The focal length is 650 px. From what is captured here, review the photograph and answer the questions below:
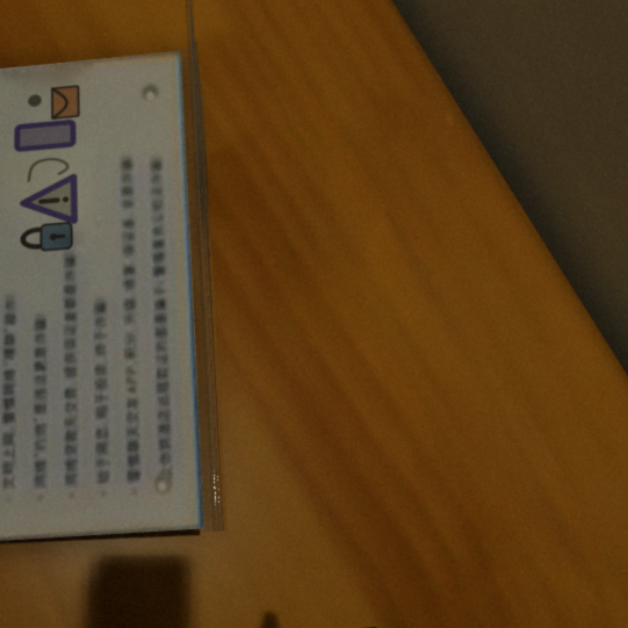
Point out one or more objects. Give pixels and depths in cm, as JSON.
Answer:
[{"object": "acrylic sign", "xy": [35, 327], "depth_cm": 18.8}]

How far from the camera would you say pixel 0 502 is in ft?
0.560

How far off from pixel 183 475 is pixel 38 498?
0.138 feet

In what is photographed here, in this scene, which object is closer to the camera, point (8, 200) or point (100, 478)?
point (100, 478)

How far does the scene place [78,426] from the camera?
0.179 meters

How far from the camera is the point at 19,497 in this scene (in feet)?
0.563

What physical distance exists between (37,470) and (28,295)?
0.174ft

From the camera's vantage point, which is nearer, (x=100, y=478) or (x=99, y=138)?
(x=100, y=478)

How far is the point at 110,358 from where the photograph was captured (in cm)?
18.6

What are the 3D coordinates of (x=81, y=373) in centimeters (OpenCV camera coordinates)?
(-6.8, 1.7, 18.4)

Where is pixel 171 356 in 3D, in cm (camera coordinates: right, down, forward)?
(-4.2, 1.3, 18.7)

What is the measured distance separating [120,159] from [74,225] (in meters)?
0.025

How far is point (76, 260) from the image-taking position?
0.641ft

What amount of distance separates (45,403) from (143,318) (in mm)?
38

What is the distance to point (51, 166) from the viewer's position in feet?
0.673

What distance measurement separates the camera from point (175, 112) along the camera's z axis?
213 millimetres

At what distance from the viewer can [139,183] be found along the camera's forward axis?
20.4cm
